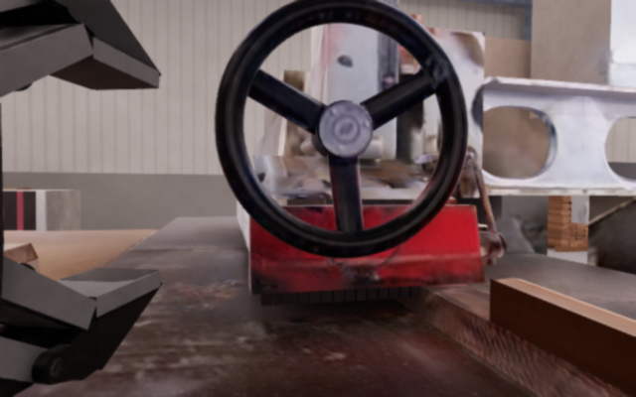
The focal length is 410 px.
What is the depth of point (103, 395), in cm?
26.9
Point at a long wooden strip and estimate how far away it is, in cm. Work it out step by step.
Location: (531, 306)
Edge pixels: (553, 355), (582, 300)
Size in pixels = sqrt((582 - 553)^2 + (355 - 300)^2) = 62 px
Physical size: about 4.0 cm
Depth = focal length * physical size / size in pixels = 410 * 4.0 / 62 = 26.5 cm
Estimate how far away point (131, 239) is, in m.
1.076
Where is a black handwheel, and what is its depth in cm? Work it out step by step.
Location: (343, 126)
Edge pixels: (213, 129), (468, 129)
Size in pixels = 468 - 213 = 255 px
Physical size: about 22.2 cm
Depth = focal length * physical size / size in pixels = 410 * 22.2 / 255 = 35.7 cm
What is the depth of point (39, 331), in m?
0.116
